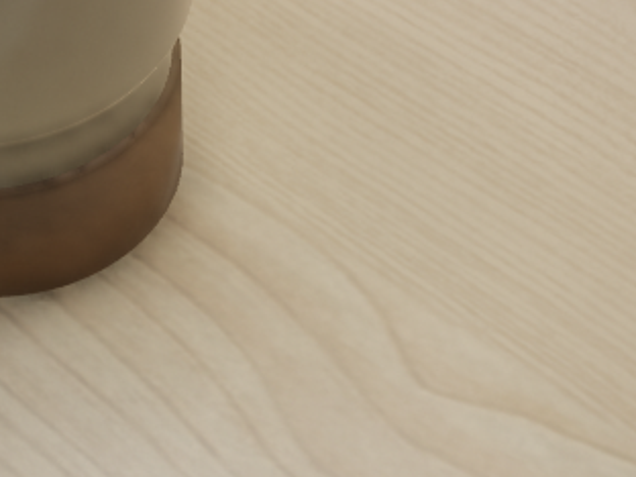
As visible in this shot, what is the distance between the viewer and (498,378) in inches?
9.26

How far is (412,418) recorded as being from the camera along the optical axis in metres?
0.229

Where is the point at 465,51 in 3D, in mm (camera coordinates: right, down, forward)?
(31, -39, 285)

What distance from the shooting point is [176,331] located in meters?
0.237

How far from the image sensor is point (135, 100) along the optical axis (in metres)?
0.221

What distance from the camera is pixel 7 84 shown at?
0.637 ft

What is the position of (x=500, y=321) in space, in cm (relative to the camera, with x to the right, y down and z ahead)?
(3.2, 1.5, 24.3)

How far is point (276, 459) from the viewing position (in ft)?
0.730

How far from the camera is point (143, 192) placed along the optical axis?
0.238 meters

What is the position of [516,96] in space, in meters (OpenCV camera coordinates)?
(0.040, -0.029, 0.278)

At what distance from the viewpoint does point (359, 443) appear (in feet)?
0.739

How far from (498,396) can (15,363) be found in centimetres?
8.4

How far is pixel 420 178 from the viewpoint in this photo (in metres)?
0.263

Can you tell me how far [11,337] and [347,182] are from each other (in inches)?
2.83
